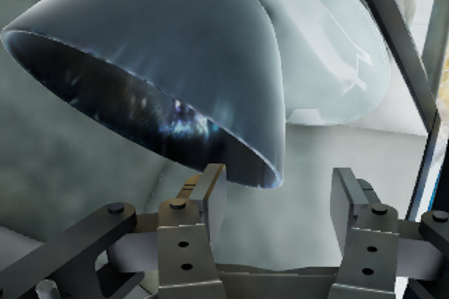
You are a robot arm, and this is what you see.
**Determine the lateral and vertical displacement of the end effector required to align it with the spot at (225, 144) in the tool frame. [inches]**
1.4 in left, 0.5 in down

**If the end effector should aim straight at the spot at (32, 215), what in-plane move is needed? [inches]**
9.0 in left, 3.6 in down

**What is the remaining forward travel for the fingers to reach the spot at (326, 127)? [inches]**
roughly 6.7 in

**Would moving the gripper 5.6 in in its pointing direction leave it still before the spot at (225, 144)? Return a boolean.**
false

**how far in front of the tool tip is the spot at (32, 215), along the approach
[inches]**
roughly 4.7 in

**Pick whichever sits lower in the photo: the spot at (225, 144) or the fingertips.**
the fingertips

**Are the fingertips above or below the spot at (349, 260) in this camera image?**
above

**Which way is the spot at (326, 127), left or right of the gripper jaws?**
right

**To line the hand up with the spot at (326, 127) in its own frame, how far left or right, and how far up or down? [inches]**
1.6 in right, 0.7 in down

